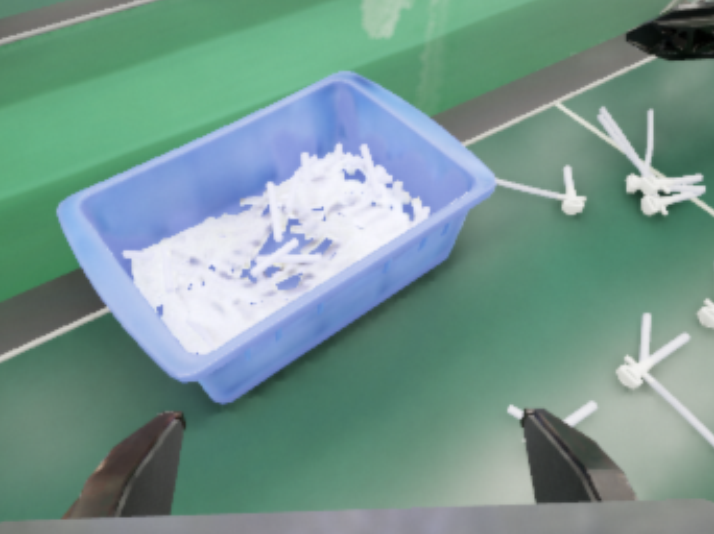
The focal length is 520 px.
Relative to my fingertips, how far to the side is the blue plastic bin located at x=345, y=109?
left: 0.7 cm
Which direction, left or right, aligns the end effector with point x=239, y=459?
left
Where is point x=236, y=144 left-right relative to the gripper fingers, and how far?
left: 7.3 cm
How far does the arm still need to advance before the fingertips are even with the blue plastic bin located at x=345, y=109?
about 27.9 cm
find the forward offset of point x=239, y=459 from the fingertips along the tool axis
about 8.0 cm
